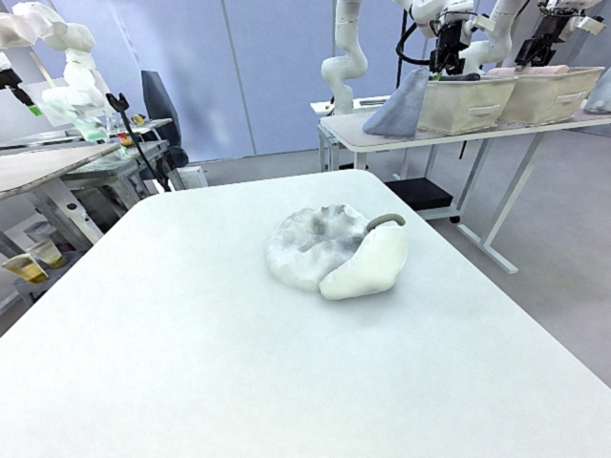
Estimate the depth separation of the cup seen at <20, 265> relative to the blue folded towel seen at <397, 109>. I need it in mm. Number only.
352
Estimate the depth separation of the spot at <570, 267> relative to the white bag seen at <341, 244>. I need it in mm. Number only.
1019
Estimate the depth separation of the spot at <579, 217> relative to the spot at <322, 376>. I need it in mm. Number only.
1498
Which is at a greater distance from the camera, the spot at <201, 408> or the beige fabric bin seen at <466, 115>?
beige fabric bin seen at <466, 115>
